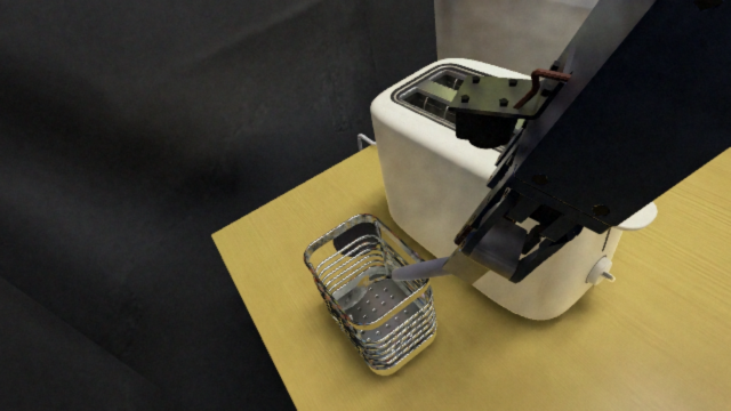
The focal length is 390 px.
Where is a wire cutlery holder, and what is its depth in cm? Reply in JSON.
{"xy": [403, 315], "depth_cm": 38.3}
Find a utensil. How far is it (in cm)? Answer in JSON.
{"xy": [407, 274], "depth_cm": 30.0}
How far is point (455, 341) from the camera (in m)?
0.37
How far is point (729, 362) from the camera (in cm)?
31.3
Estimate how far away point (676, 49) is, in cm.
9.5
